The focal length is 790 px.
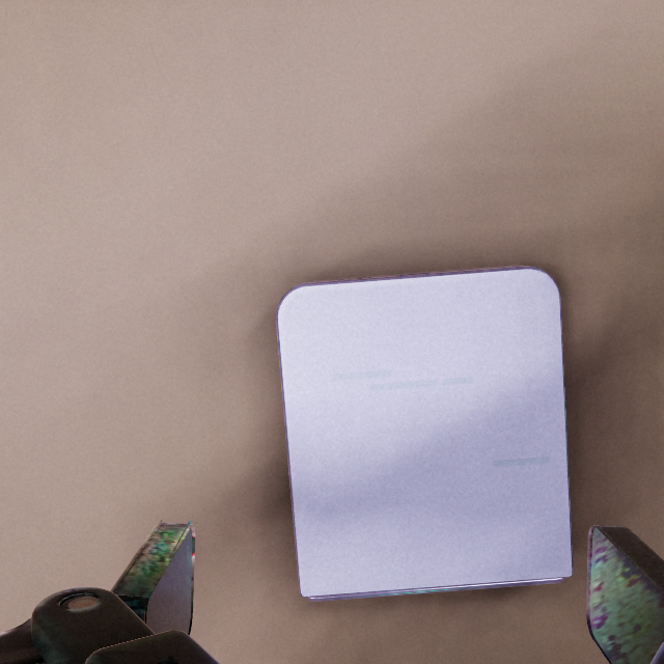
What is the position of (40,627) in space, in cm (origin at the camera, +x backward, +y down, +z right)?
(-10.2, 3.8, -3.8)

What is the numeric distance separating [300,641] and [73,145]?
0.155m

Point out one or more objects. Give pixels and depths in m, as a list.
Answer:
- lavender rectangular slab (409, 379): 0.206 m

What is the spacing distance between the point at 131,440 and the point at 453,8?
14.9 cm

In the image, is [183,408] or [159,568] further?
[183,408]

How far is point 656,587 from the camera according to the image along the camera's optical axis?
121 mm

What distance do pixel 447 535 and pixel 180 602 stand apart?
0.091 meters

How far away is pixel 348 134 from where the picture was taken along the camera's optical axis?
0.215 metres

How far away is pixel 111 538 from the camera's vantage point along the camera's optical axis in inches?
8.95

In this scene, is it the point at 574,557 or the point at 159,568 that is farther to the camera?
the point at 574,557

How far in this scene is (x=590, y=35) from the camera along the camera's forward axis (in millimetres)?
212

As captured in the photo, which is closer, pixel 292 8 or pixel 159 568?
pixel 159 568

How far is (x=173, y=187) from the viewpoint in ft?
0.710

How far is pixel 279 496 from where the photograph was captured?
0.226 metres

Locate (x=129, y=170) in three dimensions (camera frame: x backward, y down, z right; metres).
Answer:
(-0.216, -0.044, -0.056)

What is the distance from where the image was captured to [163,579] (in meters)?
0.127

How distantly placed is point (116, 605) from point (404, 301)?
0.118 metres

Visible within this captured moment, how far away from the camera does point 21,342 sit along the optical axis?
221 millimetres
